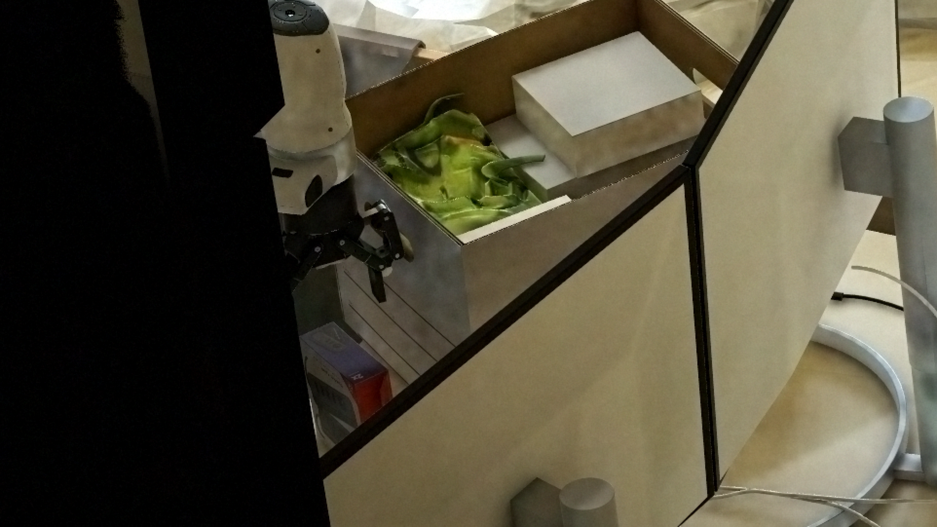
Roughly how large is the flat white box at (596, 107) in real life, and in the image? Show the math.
Real span ~ 17.2 cm
Endpoints: (531, 131), (686, 76)
Span in pixels = sqrt((686 - 531)**2 + (131 - 76)**2) = 164 px
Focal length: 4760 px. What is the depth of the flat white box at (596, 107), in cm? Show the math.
Depth = focal length * real span / span in pixels = 4760 * 17.2 / 164 = 499.2 cm
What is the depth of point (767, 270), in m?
4.361
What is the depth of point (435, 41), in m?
5.783
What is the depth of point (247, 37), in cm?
316.8
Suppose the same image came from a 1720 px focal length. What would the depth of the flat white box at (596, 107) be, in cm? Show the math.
Depth = focal length * real span / span in pixels = 1720 * 17.2 / 164 = 180.4 cm
